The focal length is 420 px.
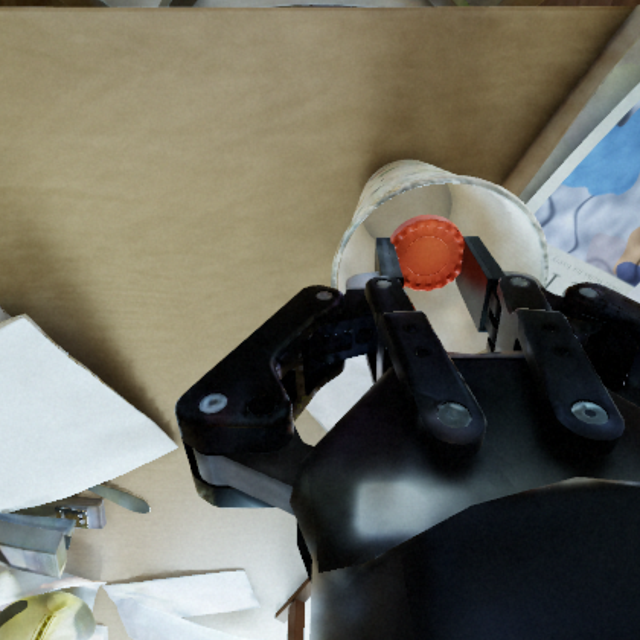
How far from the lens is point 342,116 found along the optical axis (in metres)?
0.232

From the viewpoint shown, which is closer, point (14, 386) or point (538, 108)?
point (538, 108)

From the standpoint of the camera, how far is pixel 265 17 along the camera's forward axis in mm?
209

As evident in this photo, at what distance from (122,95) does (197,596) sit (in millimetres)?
512

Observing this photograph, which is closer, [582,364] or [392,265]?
[582,364]

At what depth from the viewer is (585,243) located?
0.765ft

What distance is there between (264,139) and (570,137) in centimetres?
16.7

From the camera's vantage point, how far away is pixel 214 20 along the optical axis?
21.1 cm

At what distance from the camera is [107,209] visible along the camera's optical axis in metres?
0.270

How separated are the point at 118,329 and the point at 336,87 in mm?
226

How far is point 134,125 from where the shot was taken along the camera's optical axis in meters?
0.242

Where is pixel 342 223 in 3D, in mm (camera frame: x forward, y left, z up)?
(267, -15, 64)

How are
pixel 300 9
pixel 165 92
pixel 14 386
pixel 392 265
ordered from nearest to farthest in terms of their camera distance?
pixel 392 265, pixel 300 9, pixel 165 92, pixel 14 386

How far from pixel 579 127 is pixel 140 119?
0.239 m

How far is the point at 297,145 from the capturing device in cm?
24.2

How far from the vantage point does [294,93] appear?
0.747ft

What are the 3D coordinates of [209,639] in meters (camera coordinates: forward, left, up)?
(0.525, 0.123, -0.363)
